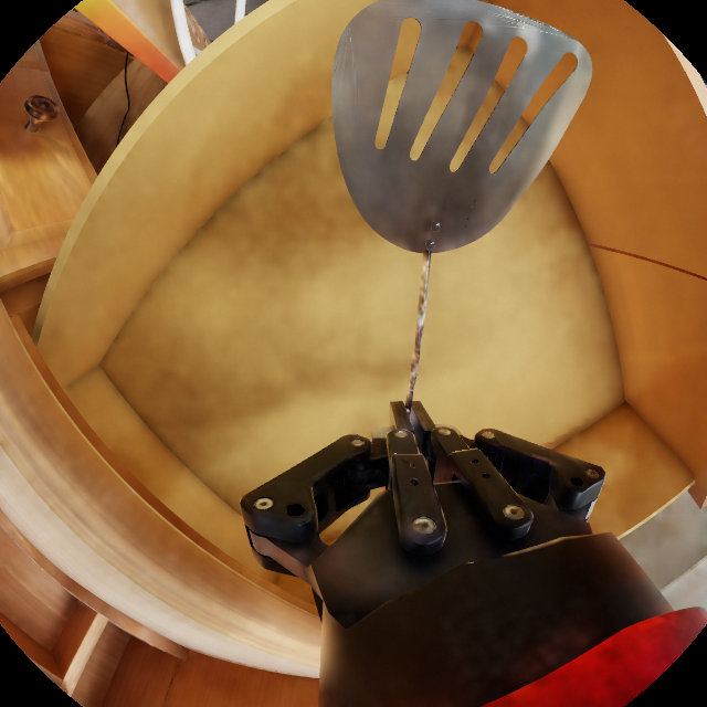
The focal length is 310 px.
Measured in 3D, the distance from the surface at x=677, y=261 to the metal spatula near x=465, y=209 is 4.3in.
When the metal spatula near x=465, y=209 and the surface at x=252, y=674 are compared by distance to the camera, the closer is the metal spatula near x=465, y=209.
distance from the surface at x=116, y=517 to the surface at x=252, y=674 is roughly 10.2in
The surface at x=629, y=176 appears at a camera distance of 3.2in.
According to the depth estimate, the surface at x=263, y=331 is 8.1in from the camera.
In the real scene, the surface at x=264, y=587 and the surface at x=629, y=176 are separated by 11.3in, point to point.
